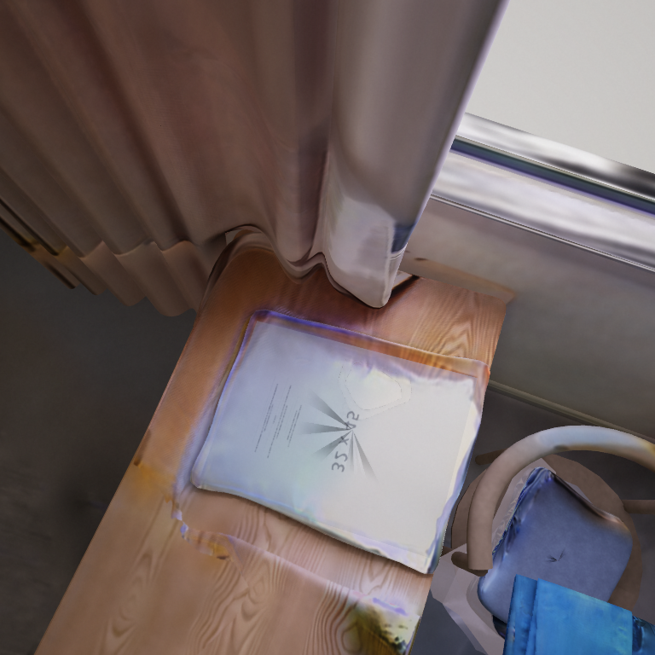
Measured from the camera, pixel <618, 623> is 91.0 cm away.
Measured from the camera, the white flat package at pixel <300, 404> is 105.4 cm away.
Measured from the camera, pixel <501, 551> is 121.0 cm away.
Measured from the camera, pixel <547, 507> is 124.1 cm away.
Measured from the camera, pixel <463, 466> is 103.4 cm away.
